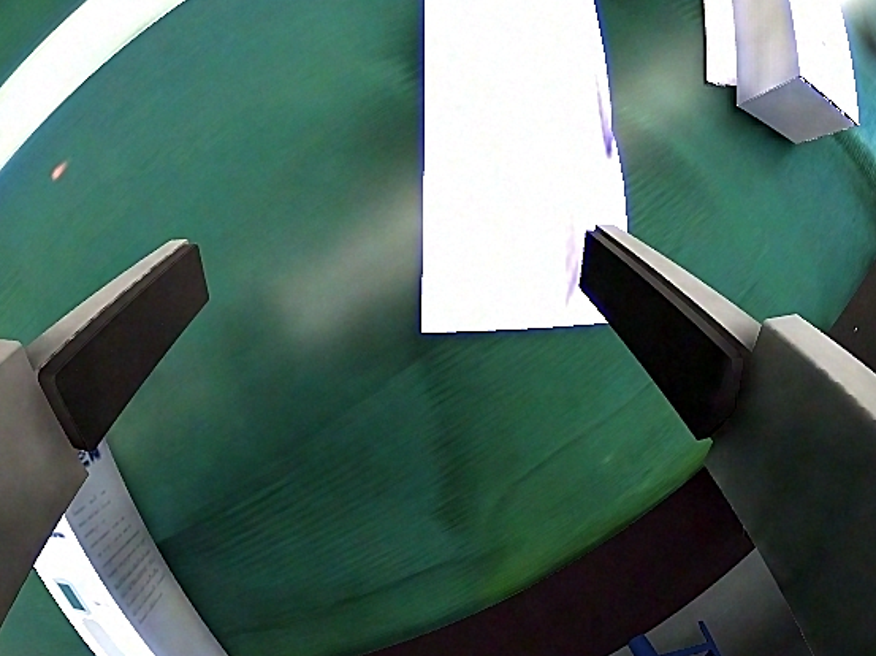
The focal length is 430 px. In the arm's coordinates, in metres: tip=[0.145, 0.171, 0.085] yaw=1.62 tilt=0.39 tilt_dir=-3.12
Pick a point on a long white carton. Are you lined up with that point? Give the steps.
Long white carton: at (797, 84)
Spot straight below the gripper: (395, 264)
Offset right in the image ≈ 0.170 m
Offset up in the image ≈ 0.069 m
Image right, in the arm's axes = (cos(yaw), sin(yaw)) = (cos(1.62), sin(1.62)) = (-0.049, 0.999)
Image up, in the arm's axes = (-sin(yaw), cos(yaw)) = (-0.999, -0.049)
Move = offset right × image right + offset up × image up = 0.170 × (-0.049, 0.999) + 0.069 × (-0.999, -0.049) = (-0.077, 0.166) m
Goal = tip + move = (0.145, 0.171) + (-0.077, 0.166) = (0.068, 0.337) m
Length of the move = √((-0.077)² + 0.166²) = 0.183 m
Lined up (within 0.02 m)? 0.183 ≥ 0.02, so no
